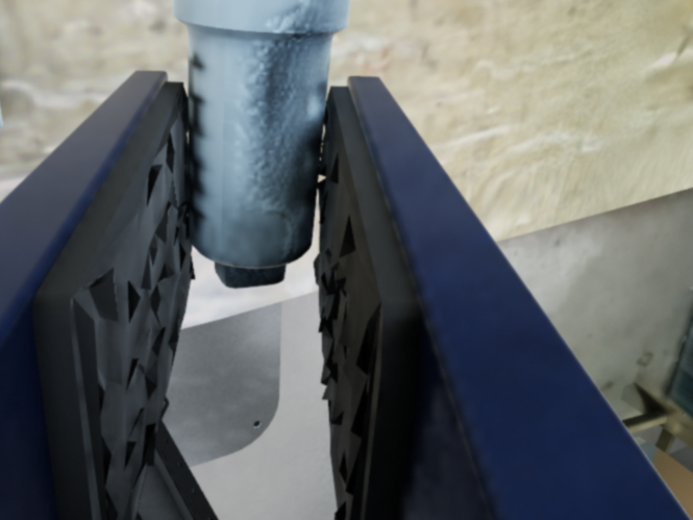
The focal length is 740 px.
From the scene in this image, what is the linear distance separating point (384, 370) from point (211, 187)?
41mm

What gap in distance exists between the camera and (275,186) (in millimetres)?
75

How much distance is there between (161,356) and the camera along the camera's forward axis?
6.5 cm

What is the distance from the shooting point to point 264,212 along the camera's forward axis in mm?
76

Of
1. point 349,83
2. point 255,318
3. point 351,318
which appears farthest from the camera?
point 255,318

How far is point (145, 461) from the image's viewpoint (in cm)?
5.9

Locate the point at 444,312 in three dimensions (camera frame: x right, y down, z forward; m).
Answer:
(0.005, 0.003, 0.038)

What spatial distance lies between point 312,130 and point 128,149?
0.070 ft

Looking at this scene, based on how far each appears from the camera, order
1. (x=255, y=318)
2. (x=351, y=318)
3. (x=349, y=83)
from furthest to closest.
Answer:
(x=255, y=318), (x=349, y=83), (x=351, y=318)

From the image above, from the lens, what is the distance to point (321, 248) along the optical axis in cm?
8.5

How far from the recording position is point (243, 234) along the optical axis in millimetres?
76

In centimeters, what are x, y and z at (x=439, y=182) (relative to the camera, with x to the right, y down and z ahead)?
(0.7, -0.6, 5.4)

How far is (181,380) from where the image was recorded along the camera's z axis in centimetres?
88.5

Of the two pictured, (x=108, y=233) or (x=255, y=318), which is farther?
(x=255, y=318)

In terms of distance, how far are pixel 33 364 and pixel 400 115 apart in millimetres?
43

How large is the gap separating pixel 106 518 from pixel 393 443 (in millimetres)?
19

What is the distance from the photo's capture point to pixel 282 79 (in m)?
0.070

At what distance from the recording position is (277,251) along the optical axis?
7.8cm

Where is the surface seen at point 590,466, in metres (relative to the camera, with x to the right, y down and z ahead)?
(0.009, 0.008, 0.028)

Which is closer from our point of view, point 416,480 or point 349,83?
point 416,480

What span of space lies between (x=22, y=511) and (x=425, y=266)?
0.082 ft

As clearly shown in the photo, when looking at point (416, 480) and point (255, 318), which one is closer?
point (416, 480)
